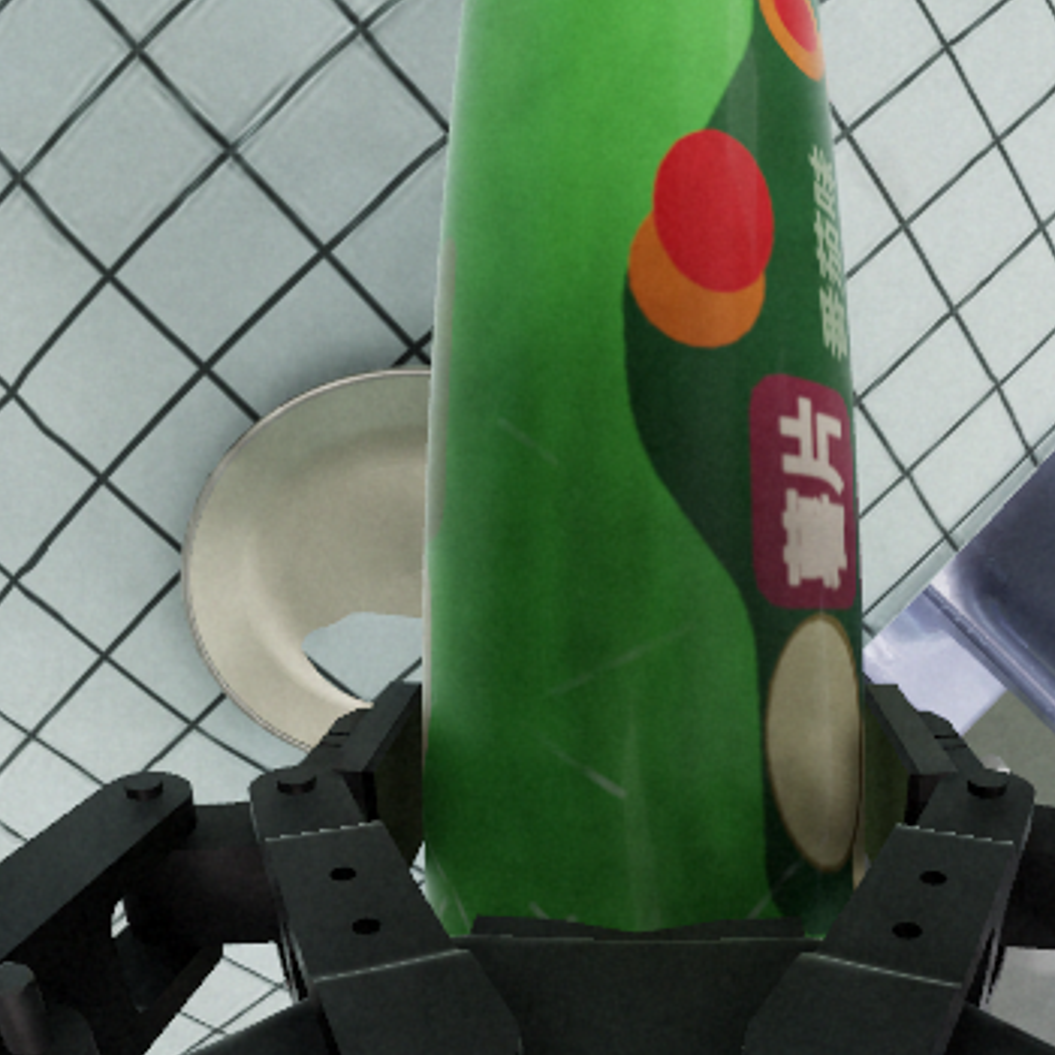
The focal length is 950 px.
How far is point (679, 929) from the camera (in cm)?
8.0
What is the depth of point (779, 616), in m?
0.114
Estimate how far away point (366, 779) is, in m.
0.110
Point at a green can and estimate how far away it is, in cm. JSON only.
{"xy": [607, 423], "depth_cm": 11.5}
